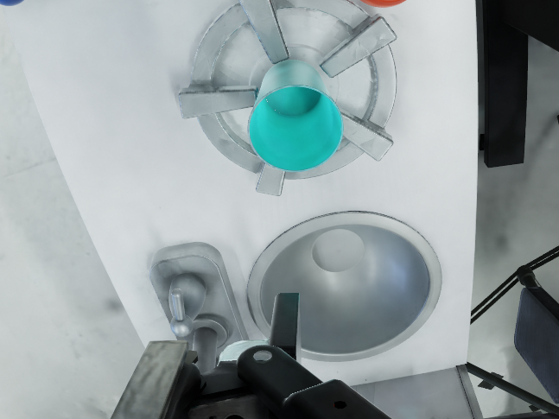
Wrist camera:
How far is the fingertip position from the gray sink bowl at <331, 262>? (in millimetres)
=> 323
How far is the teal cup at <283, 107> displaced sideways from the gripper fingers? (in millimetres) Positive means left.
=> 48
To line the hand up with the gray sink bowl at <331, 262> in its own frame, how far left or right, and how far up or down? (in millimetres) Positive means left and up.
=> [12, -96]
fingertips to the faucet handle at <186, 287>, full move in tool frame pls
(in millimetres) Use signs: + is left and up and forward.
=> [124, -74, 196]
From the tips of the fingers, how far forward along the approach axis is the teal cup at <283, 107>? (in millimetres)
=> 178
